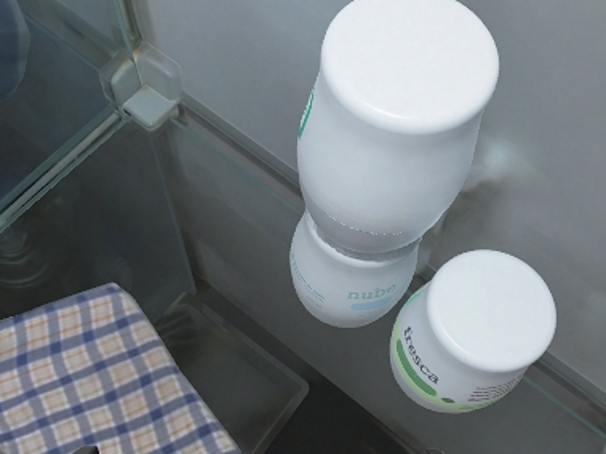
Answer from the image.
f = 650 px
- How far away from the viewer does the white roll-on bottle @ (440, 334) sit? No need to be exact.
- ~9 inches
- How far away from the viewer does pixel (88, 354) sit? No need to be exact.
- ~11 inches
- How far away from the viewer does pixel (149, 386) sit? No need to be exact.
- ~11 inches
